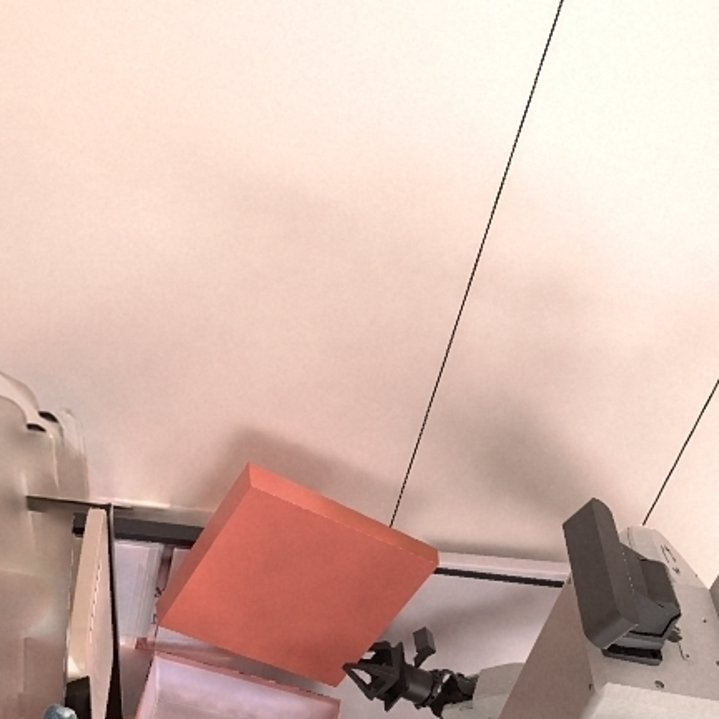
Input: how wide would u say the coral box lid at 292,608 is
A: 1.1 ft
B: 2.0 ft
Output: A
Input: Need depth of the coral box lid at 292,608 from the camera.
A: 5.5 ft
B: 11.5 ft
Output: A
